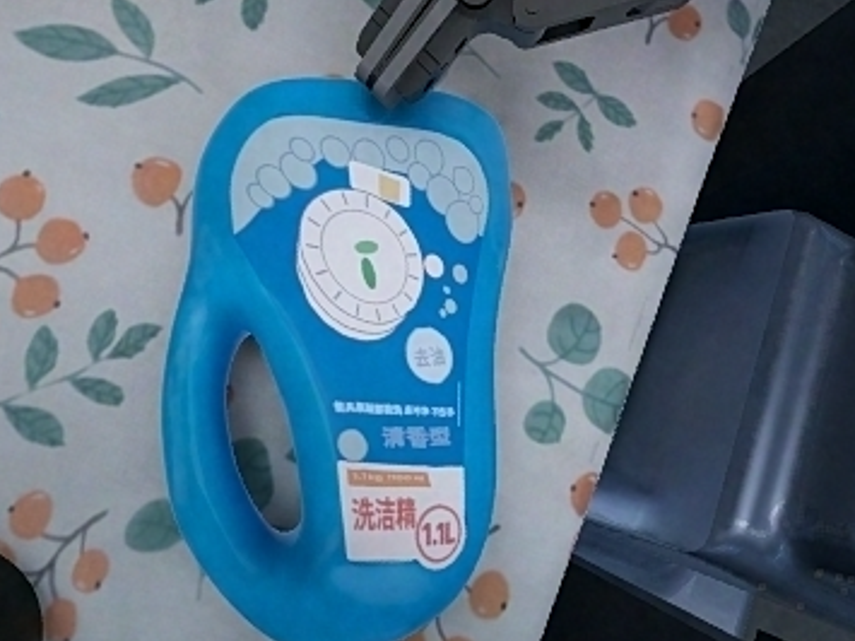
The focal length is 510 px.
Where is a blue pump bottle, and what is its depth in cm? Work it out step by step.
Pixel: (391, 309)
Edges: (166, 359), (493, 380)
Size in pixels = sqrt((493 - 166)^2 + (380 - 359)^2) = 328 px
Real size ≈ 12.6 cm
Distance from the camera = focal length * real size / size in pixels = 510 * 12.6 / 328 = 19.6 cm
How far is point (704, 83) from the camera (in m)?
0.304
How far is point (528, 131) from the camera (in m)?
0.283
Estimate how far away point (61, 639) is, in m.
0.218
